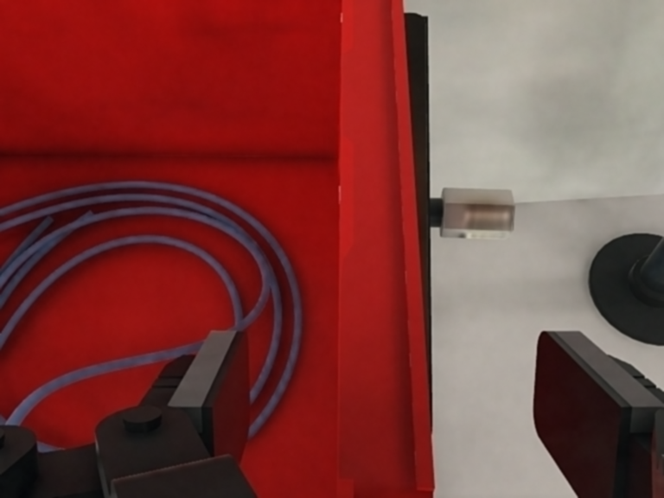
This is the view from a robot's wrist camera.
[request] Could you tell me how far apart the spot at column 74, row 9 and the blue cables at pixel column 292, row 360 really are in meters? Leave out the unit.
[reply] 0.148
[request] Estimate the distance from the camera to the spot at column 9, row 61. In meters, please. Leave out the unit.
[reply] 0.259
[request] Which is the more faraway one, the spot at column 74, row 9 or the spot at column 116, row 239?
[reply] spot at column 116, row 239
